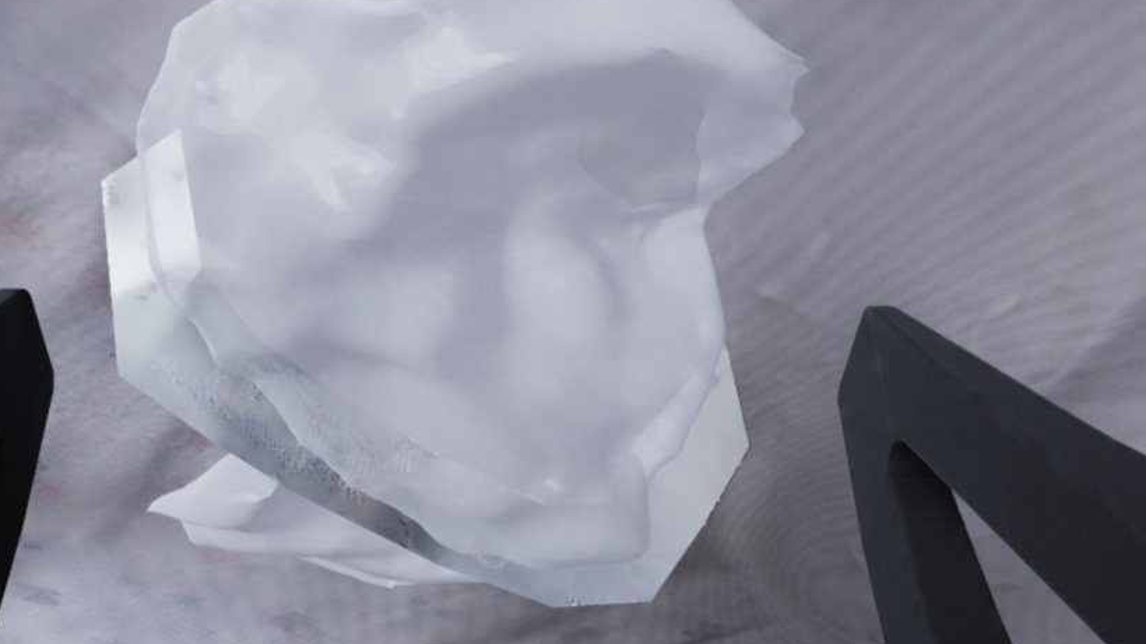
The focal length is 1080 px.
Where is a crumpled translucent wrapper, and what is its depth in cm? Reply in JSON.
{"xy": [387, 147], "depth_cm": 9.9}
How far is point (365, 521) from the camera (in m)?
0.123
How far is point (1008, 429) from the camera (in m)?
0.086
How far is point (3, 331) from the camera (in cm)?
10.8
